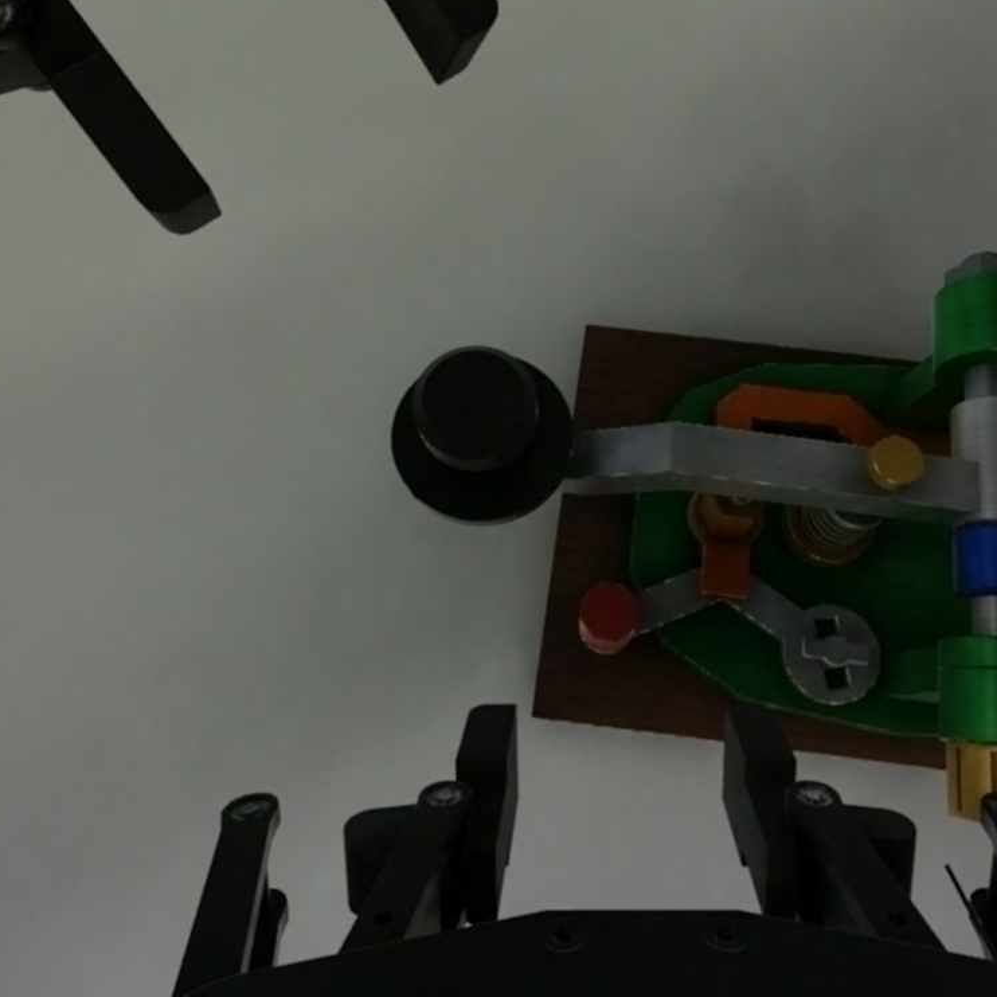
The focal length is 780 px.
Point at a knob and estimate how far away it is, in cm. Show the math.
Position in the image: (477, 407)
Edge pixels: (474, 345), (474, 472)
Apparent size = 472 - 345 = 127 px
Actual size ≈ 2.7 cm
Depth = focal length * actual size / apparent size = 780 * 2.7 / 127 = 16.6 cm
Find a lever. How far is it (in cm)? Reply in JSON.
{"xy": [966, 499], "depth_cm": 17.1}
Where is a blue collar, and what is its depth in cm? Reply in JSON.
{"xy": [981, 562], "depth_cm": 16.7}
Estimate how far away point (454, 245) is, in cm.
28.3
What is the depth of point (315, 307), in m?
0.28
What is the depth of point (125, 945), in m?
0.21
